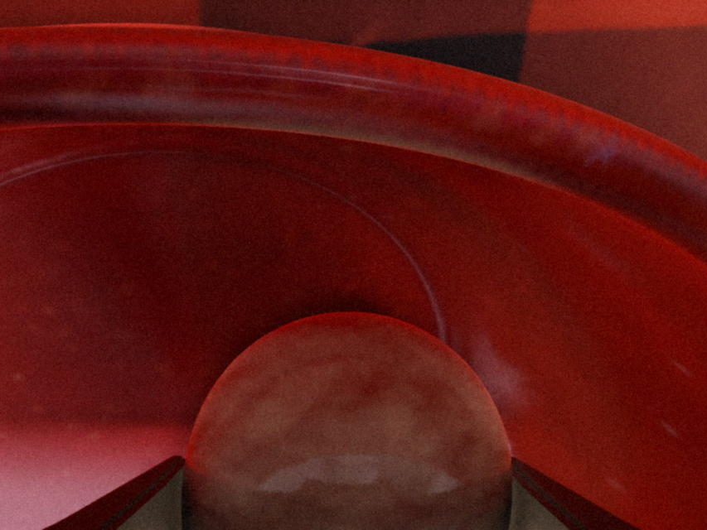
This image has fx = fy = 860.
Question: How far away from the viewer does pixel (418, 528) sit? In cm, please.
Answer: 9.3

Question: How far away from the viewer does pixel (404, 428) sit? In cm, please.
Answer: 9.5

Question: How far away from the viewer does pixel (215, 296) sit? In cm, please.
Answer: 12.2

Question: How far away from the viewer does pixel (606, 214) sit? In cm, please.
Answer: 8.7

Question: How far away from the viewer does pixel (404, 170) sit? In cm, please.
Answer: 10.8

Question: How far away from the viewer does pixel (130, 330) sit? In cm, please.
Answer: 12.3

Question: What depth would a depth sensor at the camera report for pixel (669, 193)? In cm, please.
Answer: 5.4

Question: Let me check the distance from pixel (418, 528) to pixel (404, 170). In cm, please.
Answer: 4.3

